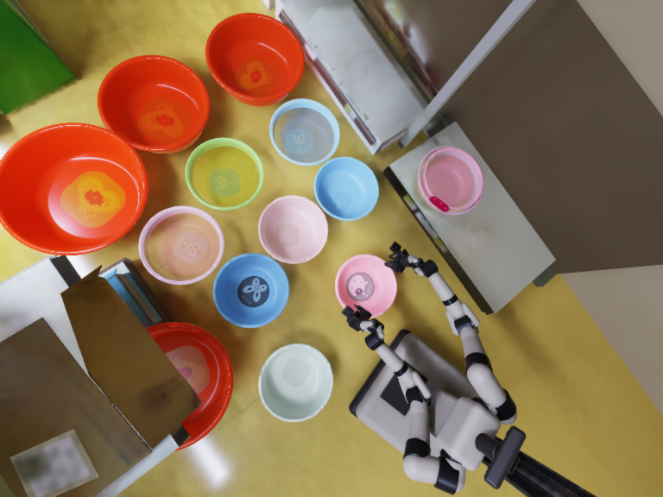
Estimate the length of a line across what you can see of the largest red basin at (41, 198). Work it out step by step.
Real size ≈ 60.0 cm
Edges: (74, 122), (74, 255)
Size in pixels = 255 − 122 = 133 px
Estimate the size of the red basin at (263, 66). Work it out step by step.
Real size ≈ 50.5 cm
Edges: (220, 22), (290, 92)
Size in pixels = √((290 − 220)² + (92 − 22)²) = 99 px
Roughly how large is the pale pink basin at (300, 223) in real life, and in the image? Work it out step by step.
Real size ≈ 34.5 cm
Edges: (268, 204), (317, 254)
Size in pixels = √((317 − 268)² + (254 − 204)²) = 70 px
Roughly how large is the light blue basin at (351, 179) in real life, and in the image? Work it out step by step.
Real size ≈ 34.7 cm
Edges: (314, 188), (378, 188)
Size in pixels = 378 − 314 = 64 px
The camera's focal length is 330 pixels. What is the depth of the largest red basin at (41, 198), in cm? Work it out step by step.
Depth = focal length × real size / size in pixels = 330 × 60.0 / 133 = 148.9 cm
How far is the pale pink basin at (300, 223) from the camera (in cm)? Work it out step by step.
Depth = focal length × real size / size in pixels = 330 × 34.5 / 70 = 162.6 cm
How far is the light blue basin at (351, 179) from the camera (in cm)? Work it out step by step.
Depth = focal length × real size / size in pixels = 330 × 34.7 / 64 = 178.9 cm
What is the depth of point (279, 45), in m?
1.862
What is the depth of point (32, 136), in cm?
143.6
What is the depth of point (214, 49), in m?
1.717
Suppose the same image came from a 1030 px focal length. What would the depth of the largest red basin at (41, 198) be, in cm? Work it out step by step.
Depth = focal length × real size / size in pixels = 1030 × 60.0 / 133 = 464.7 cm
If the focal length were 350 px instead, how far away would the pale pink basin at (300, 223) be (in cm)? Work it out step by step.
Depth = focal length × real size / size in pixels = 350 × 34.5 / 70 = 172.5 cm
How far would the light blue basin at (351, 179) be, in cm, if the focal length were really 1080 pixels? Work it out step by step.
Depth = focal length × real size / size in pixels = 1080 × 34.7 / 64 = 585.6 cm
